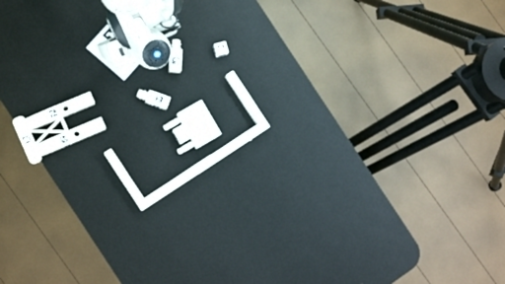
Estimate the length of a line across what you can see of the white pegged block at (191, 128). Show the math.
Physical size ≈ 10.2 cm
Edges: (176, 137), (211, 117)
Size in the image = √((211 - 176)² + (137 - 117)²) = 40 px
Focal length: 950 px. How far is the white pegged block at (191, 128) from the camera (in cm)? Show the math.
Distance = focal length · physical size / size in the image = 950 · 10.2 / 40 = 242.2 cm
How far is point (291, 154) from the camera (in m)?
2.475
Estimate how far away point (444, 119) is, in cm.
331.6
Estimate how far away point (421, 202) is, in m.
3.273
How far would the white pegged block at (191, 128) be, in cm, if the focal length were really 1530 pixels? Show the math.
Distance = focal length · physical size / size in the image = 1530 · 10.2 / 40 = 390.1 cm
